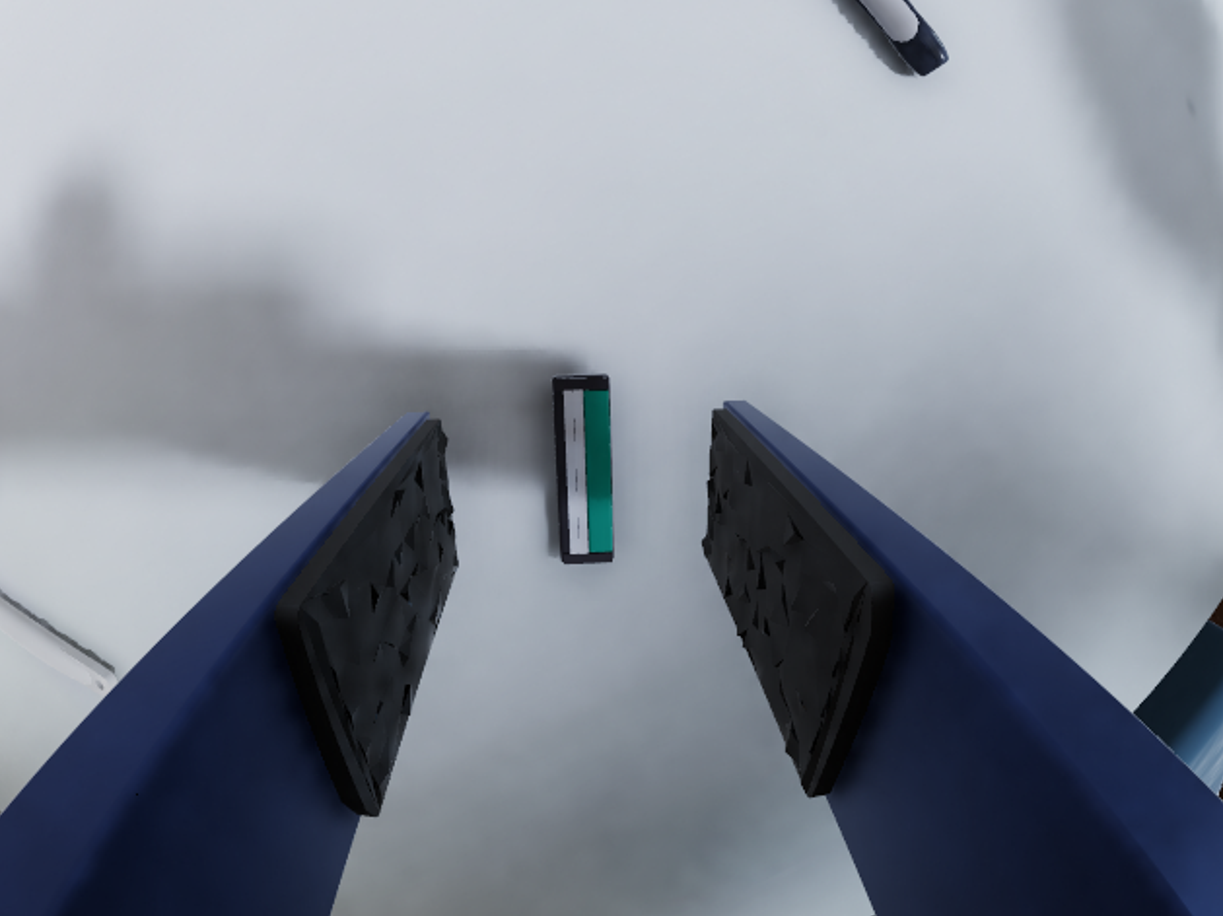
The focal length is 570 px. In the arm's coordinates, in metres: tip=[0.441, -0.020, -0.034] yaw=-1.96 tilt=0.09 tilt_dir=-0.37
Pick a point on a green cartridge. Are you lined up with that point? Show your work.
Green cartridge: at (584, 436)
Spot straight below the gripper: (578, 455)
Error right in the picture ≈ 0.001 m
Error up in the picture ≈ 0.004 m
Picture right, in the arm's axes = (cos(yaw), sin(yaw)) = (cos(-1.96), sin(-1.96)) = (-0.379, -0.925)
Picture up, in the arm's axes = (-sin(yaw), cos(yaw)) = (0.925, -0.379)
Move = error right × picture right + error up × picture up = 0.001 × (-0.379, -0.925) + 0.004 × (0.925, -0.379) = (0.003, -0.002) m
Goal = tip + move = (0.441, -0.020) + (0.003, -0.002) = (0.444, -0.022) m
Length of the move = √(0.003² + (-0.002)²) = 0.004 m
Lined up (within 0.02 m)? 0.004 < 0.02, so yes
